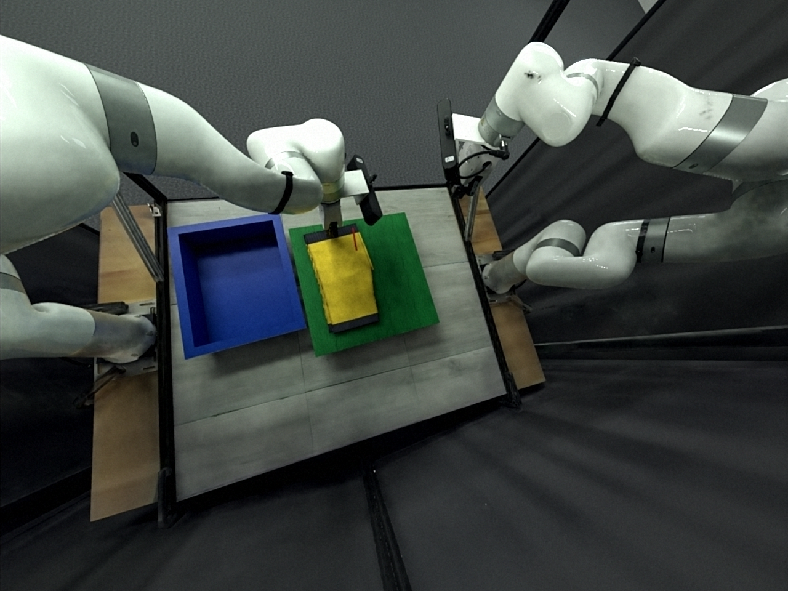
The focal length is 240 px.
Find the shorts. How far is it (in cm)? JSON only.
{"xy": [349, 289], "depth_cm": 67.9}
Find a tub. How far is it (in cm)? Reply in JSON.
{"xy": [227, 288], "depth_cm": 68.8}
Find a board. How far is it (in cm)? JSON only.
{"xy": [407, 304], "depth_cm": 71.2}
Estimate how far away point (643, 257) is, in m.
0.491
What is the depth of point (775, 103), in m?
0.299
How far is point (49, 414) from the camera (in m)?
0.756
